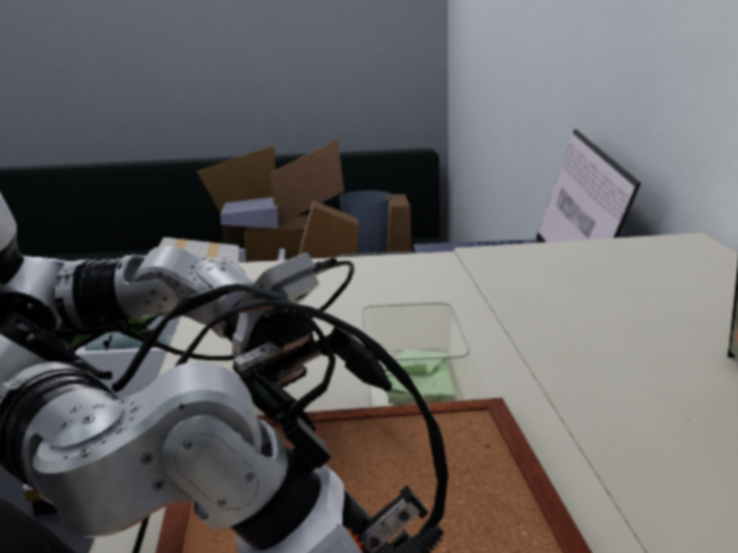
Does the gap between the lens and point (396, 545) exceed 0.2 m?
yes
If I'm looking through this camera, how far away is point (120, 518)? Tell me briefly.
The depth of point (120, 518) is 0.377 m.
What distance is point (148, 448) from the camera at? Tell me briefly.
Judging by eye, point (148, 448) is 0.379 m from the camera.
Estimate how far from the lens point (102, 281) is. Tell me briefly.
The distance from the camera to point (102, 281) is 0.767 m.
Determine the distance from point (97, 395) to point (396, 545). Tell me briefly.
Going straight from point (97, 395) to point (396, 545) covers 0.162 m.
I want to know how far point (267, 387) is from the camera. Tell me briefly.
The range from the camera to point (267, 387) is 0.680 m.
